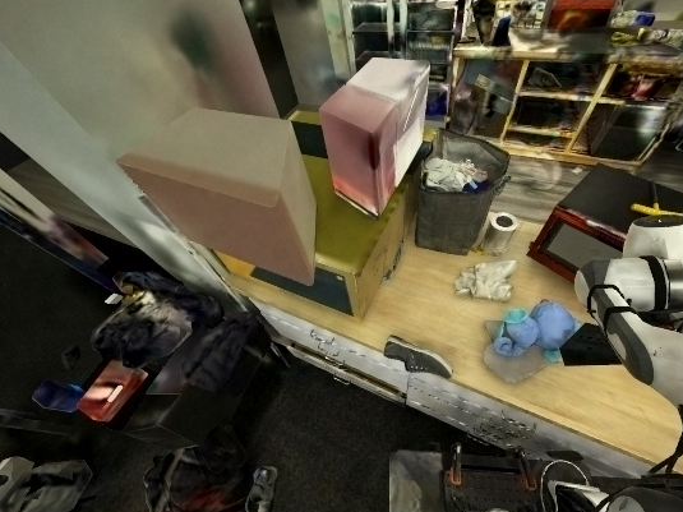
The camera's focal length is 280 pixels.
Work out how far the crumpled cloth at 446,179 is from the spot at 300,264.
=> around 0.661 m
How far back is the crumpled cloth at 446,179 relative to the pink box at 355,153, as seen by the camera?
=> around 0.255 m
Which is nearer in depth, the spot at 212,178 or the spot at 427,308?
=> the spot at 212,178
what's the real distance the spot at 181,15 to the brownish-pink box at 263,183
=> around 0.707 m
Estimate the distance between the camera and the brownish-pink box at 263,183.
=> around 0.613 m
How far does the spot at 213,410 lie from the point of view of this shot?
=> around 1.444 m
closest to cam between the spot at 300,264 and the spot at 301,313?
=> the spot at 300,264
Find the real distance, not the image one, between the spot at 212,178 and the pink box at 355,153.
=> around 0.357 m
